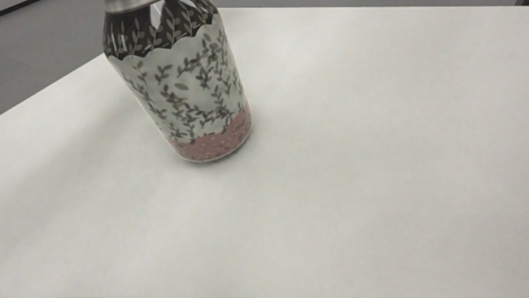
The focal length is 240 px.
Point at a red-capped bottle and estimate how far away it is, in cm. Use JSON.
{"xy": [165, 34], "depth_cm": 10.7}
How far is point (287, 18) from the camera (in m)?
0.317
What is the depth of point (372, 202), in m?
0.125
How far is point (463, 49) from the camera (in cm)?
19.2
